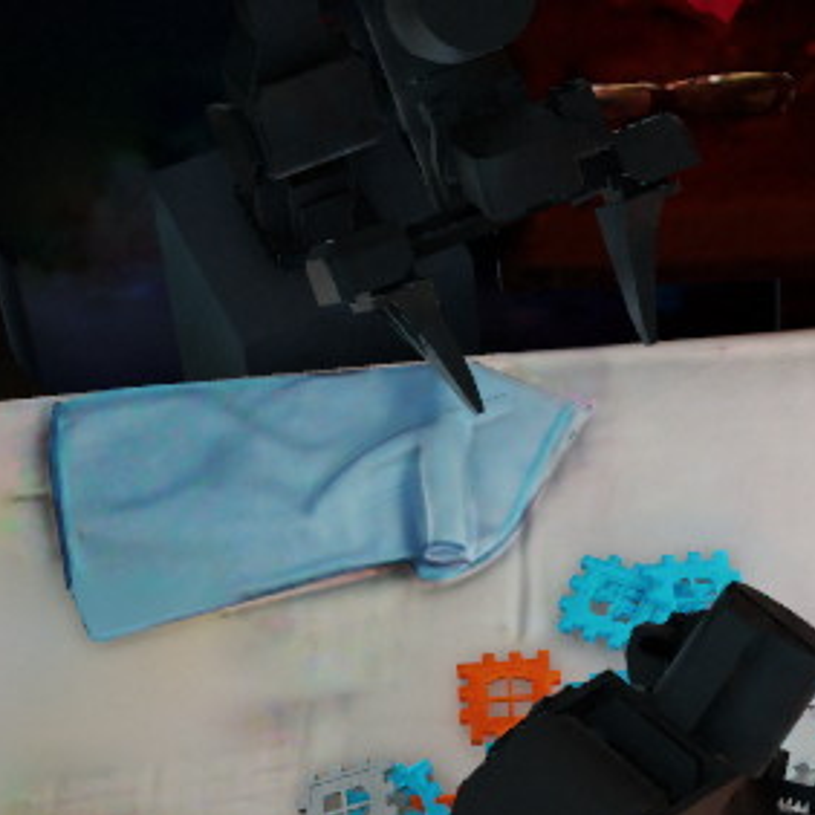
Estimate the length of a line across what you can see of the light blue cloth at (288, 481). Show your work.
Physical span ≈ 28.4 cm
Endpoints: (57, 524), (577, 429)
Span in the image = √((577 - 57)² + (524 - 429)²) = 529 px
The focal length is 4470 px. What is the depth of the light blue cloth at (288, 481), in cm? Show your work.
Depth = focal length × physical span / span in the image = 4470 × 28.4 / 529 = 240.0 cm
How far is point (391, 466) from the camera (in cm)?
241.4
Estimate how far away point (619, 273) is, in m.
2.141
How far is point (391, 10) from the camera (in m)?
2.042
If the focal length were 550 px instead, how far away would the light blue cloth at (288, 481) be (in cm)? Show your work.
Depth = focal length × physical span / span in the image = 550 × 28.4 / 529 = 29.5 cm
